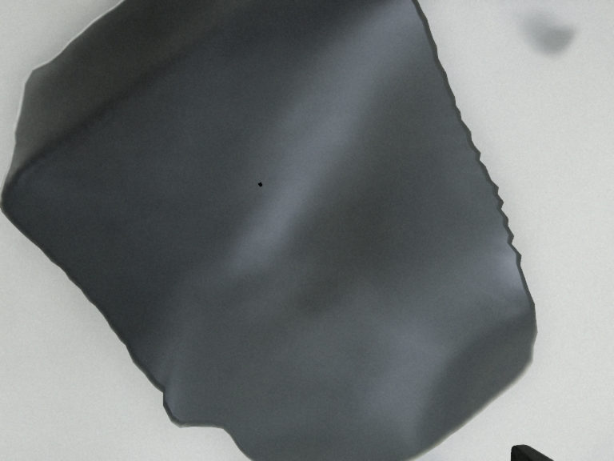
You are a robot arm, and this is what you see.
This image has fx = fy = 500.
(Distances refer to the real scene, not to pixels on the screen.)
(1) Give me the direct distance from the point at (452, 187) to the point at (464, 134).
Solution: 0.017 meters
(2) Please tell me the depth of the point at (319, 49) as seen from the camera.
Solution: 0.140 meters
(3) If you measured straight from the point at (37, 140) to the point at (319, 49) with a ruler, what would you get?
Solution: 0.083 meters
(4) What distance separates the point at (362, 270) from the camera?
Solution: 0.158 meters
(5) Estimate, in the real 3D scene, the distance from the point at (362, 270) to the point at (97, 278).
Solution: 0.080 meters
